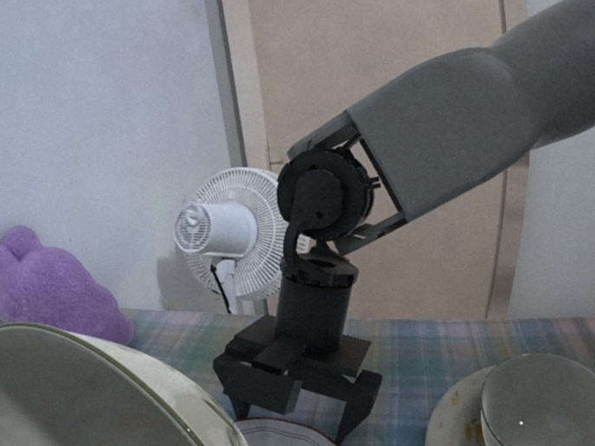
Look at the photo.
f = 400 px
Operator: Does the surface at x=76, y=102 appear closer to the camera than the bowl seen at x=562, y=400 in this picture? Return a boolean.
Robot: False
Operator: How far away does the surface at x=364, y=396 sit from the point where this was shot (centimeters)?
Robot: ~27.4 centimeters
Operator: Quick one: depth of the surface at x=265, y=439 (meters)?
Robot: ~0.321 meters
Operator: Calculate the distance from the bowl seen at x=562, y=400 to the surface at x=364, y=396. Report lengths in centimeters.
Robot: ~20.6 centimeters
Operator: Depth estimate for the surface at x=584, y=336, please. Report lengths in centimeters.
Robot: ~42.2 centimeters
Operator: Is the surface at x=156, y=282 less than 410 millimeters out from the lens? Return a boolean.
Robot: False
